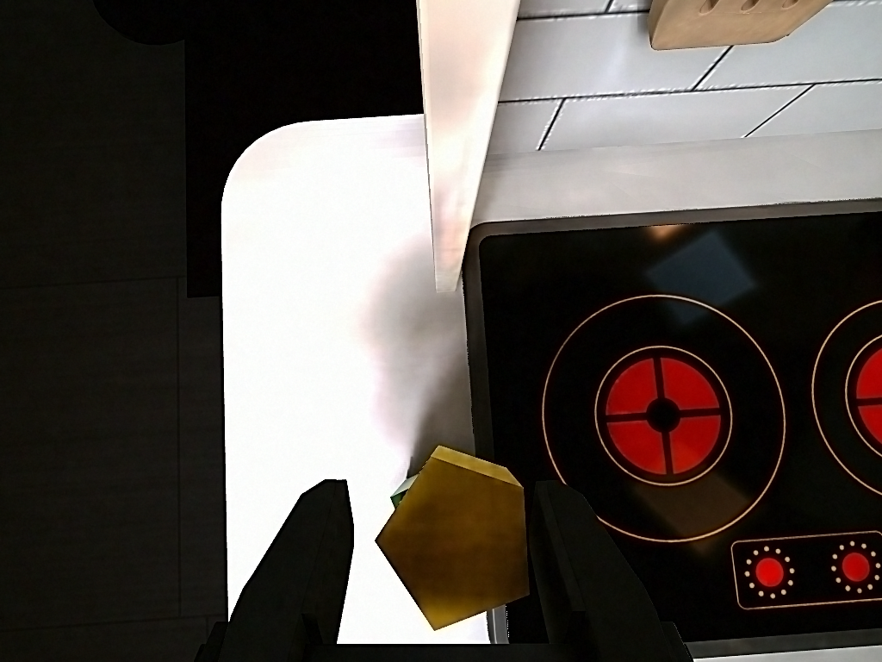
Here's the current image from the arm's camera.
- the spot at (844,414) horizontal side vs hand: Right
- the spot at (863,303) horizontal side vs hand: Right
- the spot at (608,365) horizontal side vs hand: Right
- the spot at (863,303) depth from viewpoint: 0.183 m
- the spot at (608,365) offset from fingertips along pointing direction: 0.073 m
